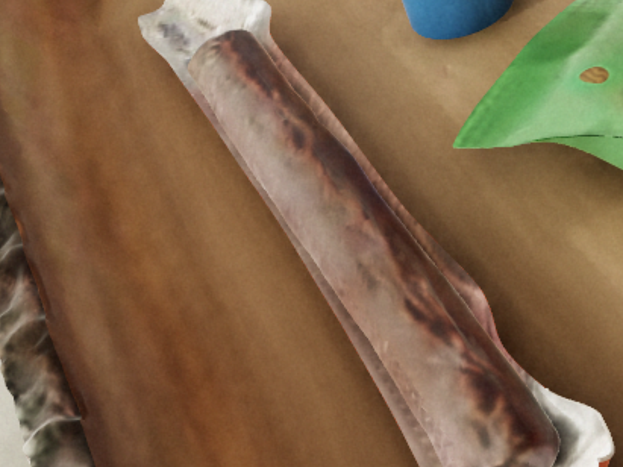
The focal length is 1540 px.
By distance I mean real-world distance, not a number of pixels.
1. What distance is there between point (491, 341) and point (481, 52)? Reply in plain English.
Straight line: 12.8 centimetres.
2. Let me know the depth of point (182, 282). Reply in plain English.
Somewhere near 36.1 centimetres.
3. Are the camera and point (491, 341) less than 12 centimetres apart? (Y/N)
N
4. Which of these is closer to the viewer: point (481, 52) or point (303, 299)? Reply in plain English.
Should be point (303, 299).
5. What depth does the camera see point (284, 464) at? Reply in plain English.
Depth: 30.6 centimetres.
